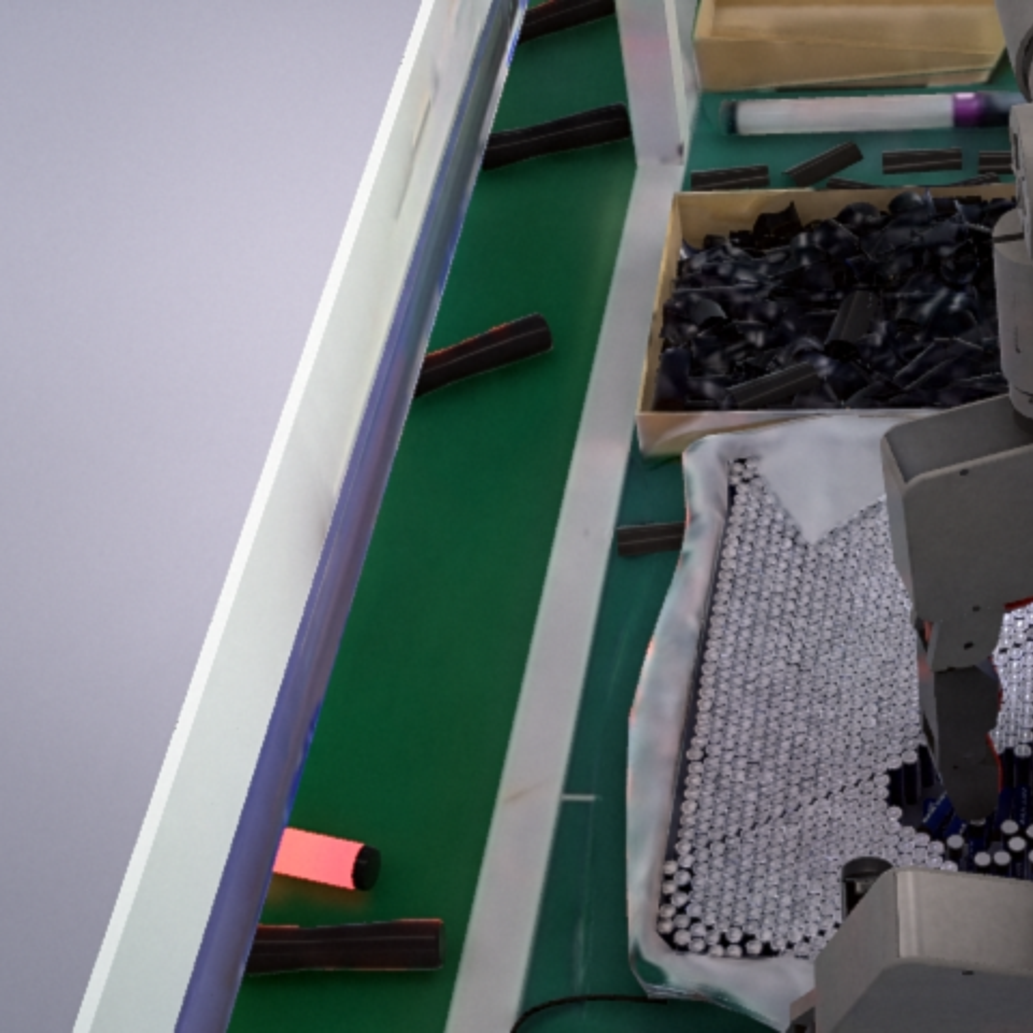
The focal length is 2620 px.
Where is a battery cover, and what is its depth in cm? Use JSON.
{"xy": [922, 156], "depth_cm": 206.1}
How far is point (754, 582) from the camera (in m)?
1.716
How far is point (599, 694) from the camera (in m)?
1.723
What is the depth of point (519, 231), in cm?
206.8
